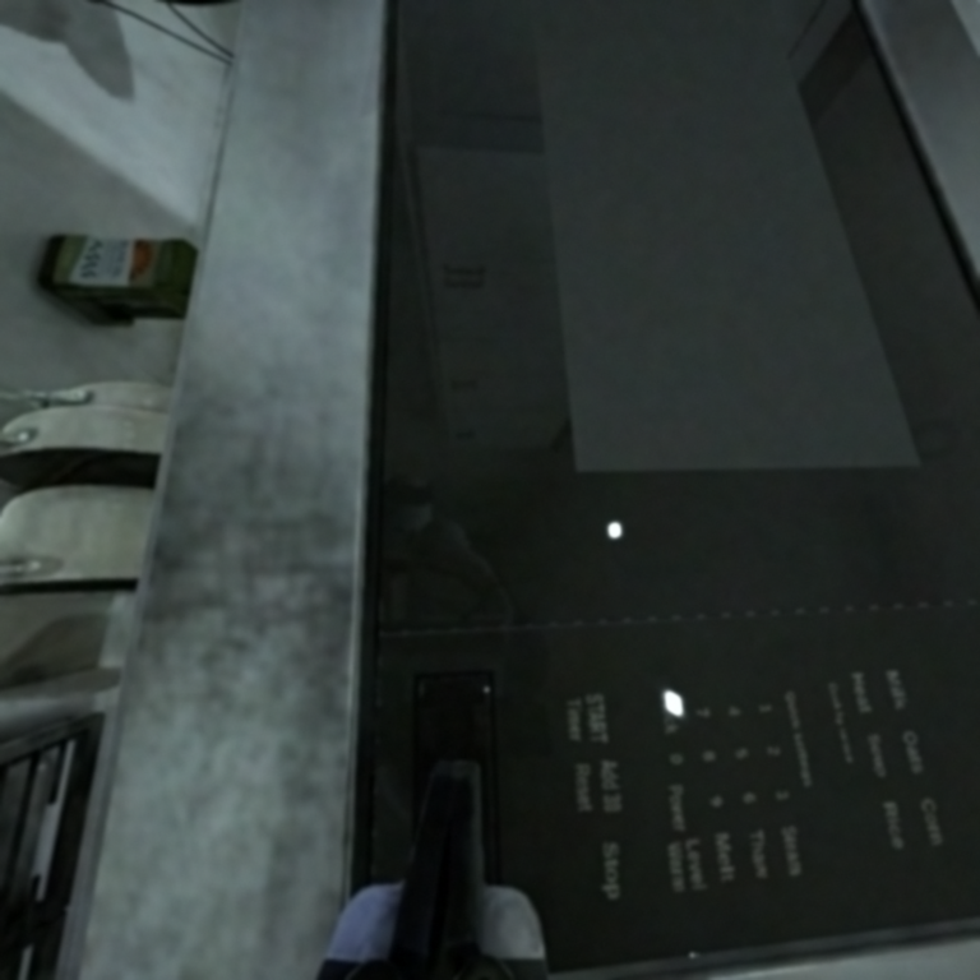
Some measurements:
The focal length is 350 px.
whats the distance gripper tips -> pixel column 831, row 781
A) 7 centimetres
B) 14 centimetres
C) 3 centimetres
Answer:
B) 14 centimetres
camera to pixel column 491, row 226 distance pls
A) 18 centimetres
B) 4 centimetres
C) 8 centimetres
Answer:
A) 18 centimetres
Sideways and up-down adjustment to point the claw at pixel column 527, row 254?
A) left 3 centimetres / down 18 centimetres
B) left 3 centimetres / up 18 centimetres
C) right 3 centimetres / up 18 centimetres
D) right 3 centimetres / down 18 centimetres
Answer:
C) right 3 centimetres / up 18 centimetres
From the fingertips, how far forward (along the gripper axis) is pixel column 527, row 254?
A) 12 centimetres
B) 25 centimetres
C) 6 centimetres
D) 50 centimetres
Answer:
A) 12 centimetres
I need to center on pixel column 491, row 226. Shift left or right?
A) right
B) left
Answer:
A) right
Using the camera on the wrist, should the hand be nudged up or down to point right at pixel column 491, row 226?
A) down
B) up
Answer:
B) up
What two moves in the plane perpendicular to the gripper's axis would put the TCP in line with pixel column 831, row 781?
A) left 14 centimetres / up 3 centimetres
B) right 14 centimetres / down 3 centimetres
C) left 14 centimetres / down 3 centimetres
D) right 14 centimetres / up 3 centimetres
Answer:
B) right 14 centimetres / down 3 centimetres
